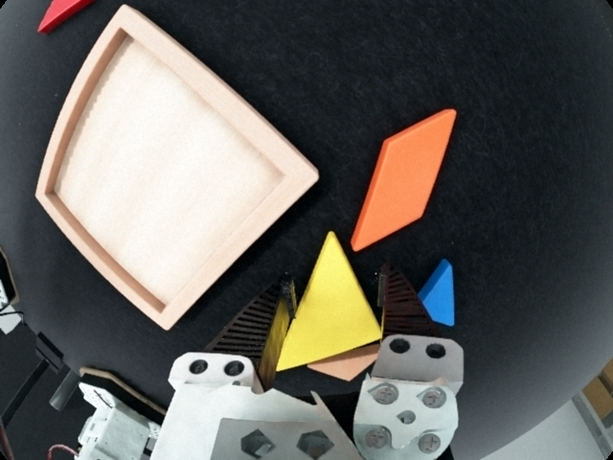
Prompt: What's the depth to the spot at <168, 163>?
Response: From where the picture was taken, the spot at <168, 163> is about 10.1 cm away.

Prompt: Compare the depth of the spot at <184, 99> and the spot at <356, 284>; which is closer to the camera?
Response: Depth-wise, of the spot at <184, 99> and the spot at <356, 284>, the nearer is the spot at <184, 99>.

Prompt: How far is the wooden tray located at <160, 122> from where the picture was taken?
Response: Seen from the camera, the wooden tray located at <160, 122> lies at a depth of 9.3 cm.

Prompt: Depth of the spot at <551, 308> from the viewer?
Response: From the lens, the spot at <551, 308> is about 14.1 cm away.

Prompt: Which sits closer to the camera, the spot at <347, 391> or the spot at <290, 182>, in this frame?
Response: Between the spot at <347, 391> and the spot at <290, 182>, the one more in the foreground is the spot at <290, 182>.

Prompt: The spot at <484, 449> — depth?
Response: As far as I can tell, the spot at <484, 449> is 29.7 cm from the camera.

